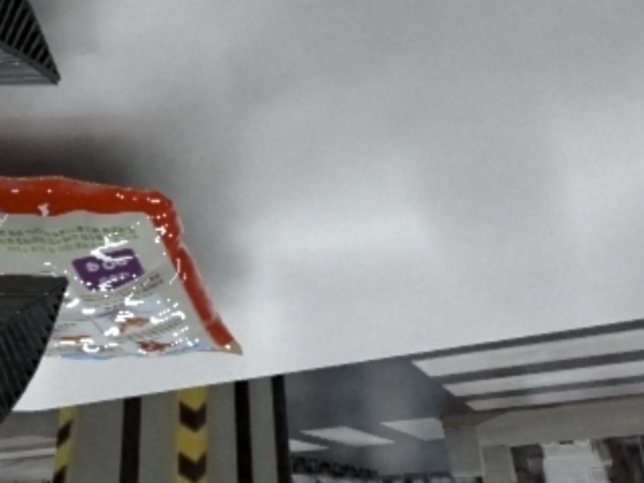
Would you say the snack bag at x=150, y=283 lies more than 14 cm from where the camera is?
yes

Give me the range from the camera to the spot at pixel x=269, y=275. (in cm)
38.1 cm

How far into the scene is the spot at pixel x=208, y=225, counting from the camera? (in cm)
30.9 cm

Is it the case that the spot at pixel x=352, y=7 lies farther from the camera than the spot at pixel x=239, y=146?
no

